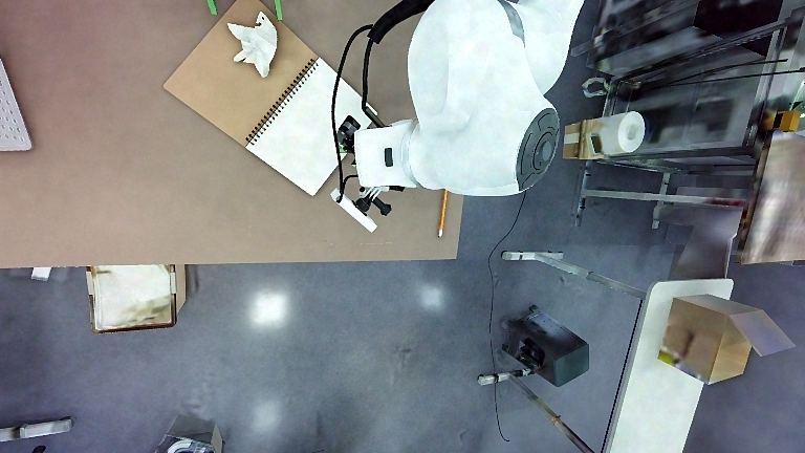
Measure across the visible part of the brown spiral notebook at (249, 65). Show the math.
Real size: about 20.8 cm
Opposite edges: (205, 117), (285, 25)
Apparent size = sqrt((285 - 205)^2 + (117 - 25)^2) = 122 px
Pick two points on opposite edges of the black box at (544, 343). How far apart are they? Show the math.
Real size: about 37.3 cm
Opposite edges: (527, 368), (559, 323)
Apparent size = sqrt((559 - 527)^2 + (368 - 323)^2) = 55 px
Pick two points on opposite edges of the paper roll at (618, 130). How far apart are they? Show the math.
Real size: about 23.2 cm
Opposite edges: (615, 114), (623, 152)
Apparent size = sqrt((623 - 615)^2 + (152 - 114)^2) = 39 px
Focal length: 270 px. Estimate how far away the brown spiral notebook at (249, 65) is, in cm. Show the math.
Depth = focal length * real size / apparent size = 270 * 20.8 / 122 = 46.0 cm
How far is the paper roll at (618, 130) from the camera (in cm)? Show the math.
Depth = focal length * real size / apparent size = 270 * 23.2 / 39 = 160.6 cm
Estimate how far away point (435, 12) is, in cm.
22.0
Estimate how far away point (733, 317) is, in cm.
91.3
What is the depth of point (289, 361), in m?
1.494
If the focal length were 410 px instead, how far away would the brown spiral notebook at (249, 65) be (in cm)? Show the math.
Depth = focal length * real size / apparent size = 410 * 20.8 / 122 = 69.9 cm
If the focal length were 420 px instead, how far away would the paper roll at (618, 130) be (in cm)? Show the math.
Depth = focal length * real size / apparent size = 420 * 23.2 / 39 = 249.8 cm
